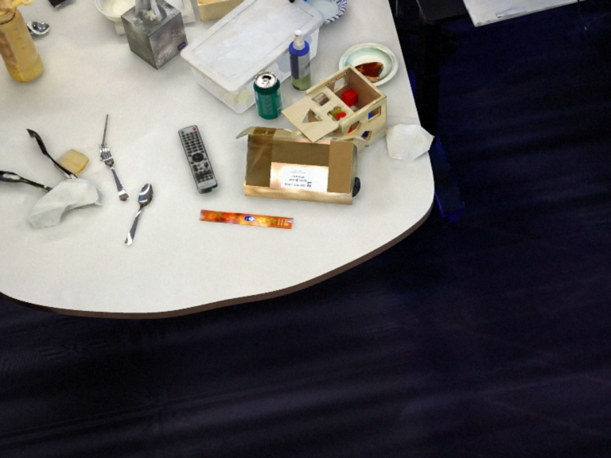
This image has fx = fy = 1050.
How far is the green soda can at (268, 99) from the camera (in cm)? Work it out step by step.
Real span ~ 12.7 cm
Edges: (264, 71), (271, 120)
Span in the image = sqrt((271 - 264)**2 + (120 - 71)**2) = 49 px
Depth = focal length * real span / span in the image = 1050 * 12.7 / 49 = 272.1 cm
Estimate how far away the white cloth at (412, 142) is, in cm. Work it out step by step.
Real span ~ 10.9 cm
Edges: (386, 140), (431, 144)
Span in the image = sqrt((431 - 386)**2 + (144 - 140)**2) = 45 px
Depth = focal length * real span / span in the image = 1050 * 10.9 / 45 = 254.3 cm
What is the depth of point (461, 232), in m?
3.30
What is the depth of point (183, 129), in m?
2.60
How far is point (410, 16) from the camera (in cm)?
384.9
